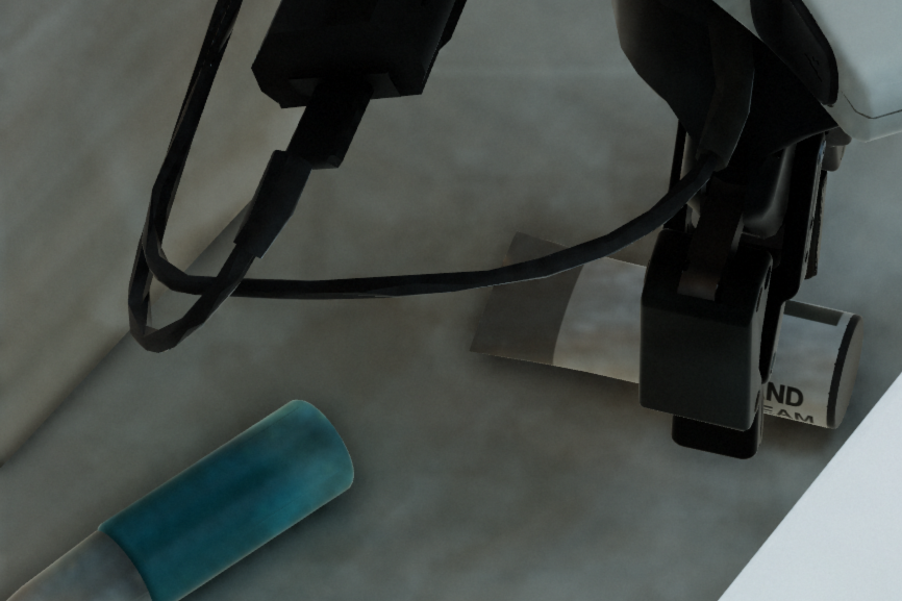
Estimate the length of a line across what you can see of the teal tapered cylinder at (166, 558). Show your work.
True size ≈ 2.7 cm
Endpoints: (130, 504), (189, 593)
Apparent size = √((189 - 130)² + (593 - 504)²) = 107 px
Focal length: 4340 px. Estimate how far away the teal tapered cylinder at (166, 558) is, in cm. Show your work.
Depth = focal length · true size / apparent size = 4340 · 2.7 / 107 = 109.5 cm
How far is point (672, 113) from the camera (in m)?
1.180
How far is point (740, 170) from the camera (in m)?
1.006
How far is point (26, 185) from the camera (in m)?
1.051
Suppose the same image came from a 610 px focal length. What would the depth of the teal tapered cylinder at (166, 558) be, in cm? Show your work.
Depth = focal length · true size / apparent size = 610 · 2.7 / 107 = 15.4 cm
